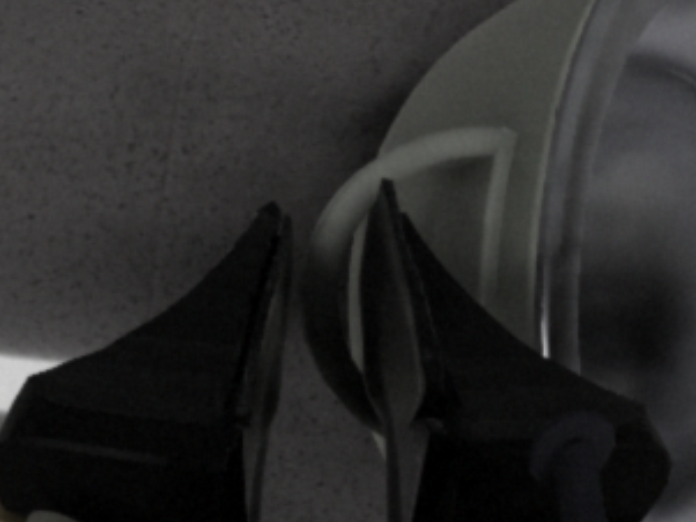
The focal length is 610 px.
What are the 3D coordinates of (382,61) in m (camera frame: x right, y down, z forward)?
(0.016, -0.089, 0.264)

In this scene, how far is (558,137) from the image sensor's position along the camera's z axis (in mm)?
106

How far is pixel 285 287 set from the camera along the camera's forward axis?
10.6 cm

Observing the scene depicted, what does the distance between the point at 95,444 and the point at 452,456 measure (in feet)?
0.107

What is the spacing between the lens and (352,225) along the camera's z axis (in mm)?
109

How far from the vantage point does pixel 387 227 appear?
3.90 inches

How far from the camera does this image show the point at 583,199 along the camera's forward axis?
4.67 inches

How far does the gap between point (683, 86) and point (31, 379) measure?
26.2 cm

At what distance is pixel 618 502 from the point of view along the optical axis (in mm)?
54

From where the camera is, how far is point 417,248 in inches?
3.74

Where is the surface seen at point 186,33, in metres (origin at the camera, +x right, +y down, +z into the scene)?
(-0.069, -0.094, 0.238)

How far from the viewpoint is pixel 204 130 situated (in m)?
0.241

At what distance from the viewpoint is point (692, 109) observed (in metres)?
0.230

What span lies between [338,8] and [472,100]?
13.9 cm

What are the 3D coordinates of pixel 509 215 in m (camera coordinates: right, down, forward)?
(0.031, -0.008, 0.115)
